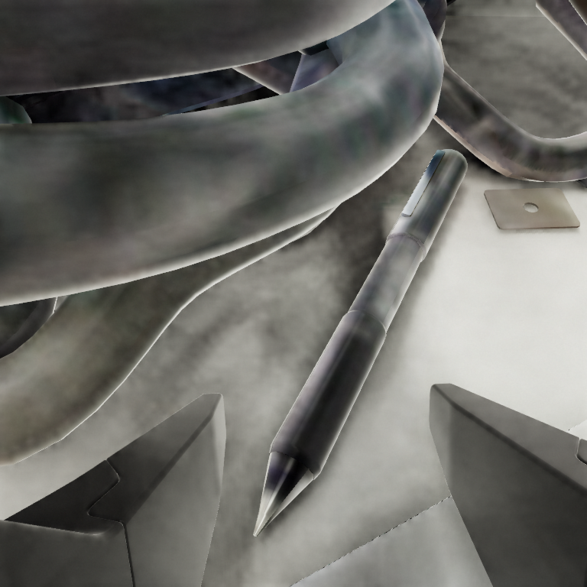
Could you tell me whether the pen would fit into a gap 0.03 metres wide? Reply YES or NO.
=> YES
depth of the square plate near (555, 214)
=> about 0.17 metres
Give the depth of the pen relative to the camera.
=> about 0.14 metres
